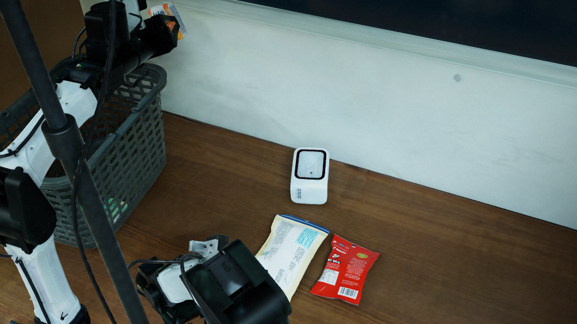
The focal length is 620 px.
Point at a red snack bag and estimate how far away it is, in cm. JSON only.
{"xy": [344, 254], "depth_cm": 134.3}
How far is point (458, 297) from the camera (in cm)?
127.4
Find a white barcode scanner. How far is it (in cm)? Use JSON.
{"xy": [316, 176], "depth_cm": 151.4}
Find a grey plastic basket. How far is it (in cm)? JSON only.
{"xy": [116, 161], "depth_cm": 134.6}
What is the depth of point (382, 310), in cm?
126.1
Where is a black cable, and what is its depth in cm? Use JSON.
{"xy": [103, 89], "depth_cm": 53.6}
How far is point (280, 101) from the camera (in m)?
1.568
